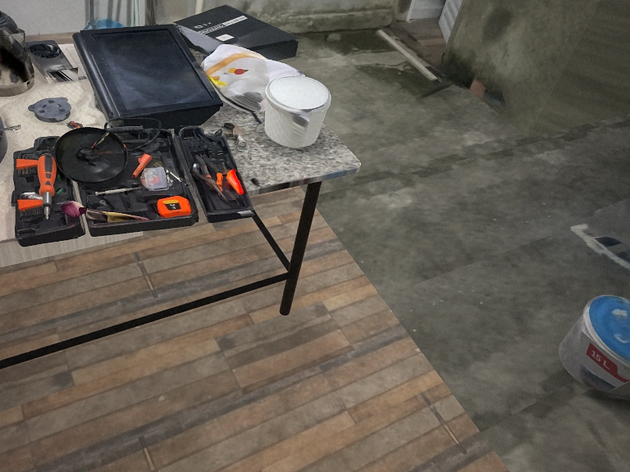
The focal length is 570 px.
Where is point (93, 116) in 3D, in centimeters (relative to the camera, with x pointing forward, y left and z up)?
(152.5, 59.5, 32.0)

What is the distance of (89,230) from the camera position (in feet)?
3.985

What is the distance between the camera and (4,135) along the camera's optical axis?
1.334m

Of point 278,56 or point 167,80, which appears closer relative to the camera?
point 167,80

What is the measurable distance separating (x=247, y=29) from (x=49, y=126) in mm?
757

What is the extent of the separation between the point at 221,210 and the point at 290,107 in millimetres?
363

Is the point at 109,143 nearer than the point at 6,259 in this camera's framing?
No

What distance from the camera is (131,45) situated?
171.5 cm

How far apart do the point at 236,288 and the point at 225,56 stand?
0.724 metres

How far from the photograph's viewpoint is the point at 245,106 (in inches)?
65.14

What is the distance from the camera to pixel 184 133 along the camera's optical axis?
1489mm

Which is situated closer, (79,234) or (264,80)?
(79,234)

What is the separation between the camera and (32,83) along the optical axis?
1.564 meters

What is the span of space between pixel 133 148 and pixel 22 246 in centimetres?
36.5

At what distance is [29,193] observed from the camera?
124.4 centimetres

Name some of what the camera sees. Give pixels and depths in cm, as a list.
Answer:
- black tv monitor [157,81]: 160.3 cm
- black tool case [243,207]: 134.1 cm
- orange tape measure [177,206]: 129.6 cm
- white plastic bucket [285,120]: 152.9 cm

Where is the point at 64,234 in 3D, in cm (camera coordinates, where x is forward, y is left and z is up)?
(119.5, 52.7, 0.3)

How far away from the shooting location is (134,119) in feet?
4.821
